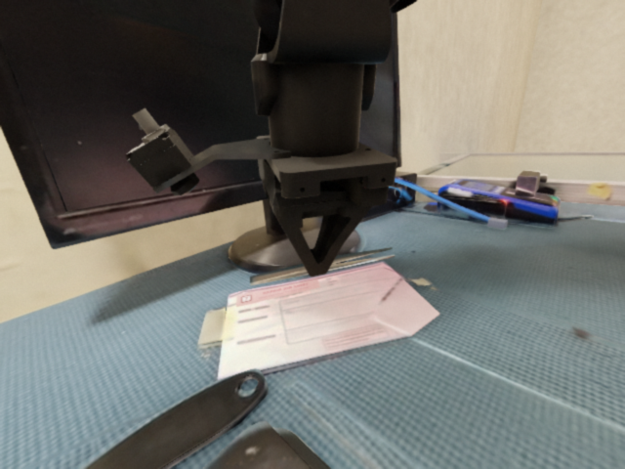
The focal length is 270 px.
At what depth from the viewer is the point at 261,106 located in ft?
0.486

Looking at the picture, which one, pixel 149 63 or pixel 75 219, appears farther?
pixel 149 63

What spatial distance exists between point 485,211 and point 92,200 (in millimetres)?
451

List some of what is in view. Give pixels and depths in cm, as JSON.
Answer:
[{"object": "black plastic scraper", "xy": [179, 419], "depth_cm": 13.6}, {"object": "blue cable", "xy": [495, 222], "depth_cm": 36.7}, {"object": "blue electronic gadget", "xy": [538, 204], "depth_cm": 35.6}, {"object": "metal tweezers", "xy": [265, 277], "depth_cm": 21.2}, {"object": "pink paper slip", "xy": [307, 329], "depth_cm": 19.6}]

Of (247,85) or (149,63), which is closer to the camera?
(149,63)

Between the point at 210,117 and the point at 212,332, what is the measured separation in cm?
18.6

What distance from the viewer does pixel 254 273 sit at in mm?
286

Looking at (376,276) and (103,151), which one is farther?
(376,276)

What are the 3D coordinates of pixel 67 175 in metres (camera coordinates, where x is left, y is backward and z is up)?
(0.168, -0.185, 0.041)

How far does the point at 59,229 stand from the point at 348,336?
211mm

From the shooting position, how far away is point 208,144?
247 mm

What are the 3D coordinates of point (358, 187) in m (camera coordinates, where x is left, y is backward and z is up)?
(-0.027, -0.155, 0.027)

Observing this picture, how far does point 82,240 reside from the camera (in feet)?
0.632

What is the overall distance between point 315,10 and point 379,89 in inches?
13.26

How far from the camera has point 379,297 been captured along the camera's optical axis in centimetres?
22.8

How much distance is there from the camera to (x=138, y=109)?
0.208m

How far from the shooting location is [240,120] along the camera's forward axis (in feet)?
0.871

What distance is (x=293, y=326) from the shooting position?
20.0 cm
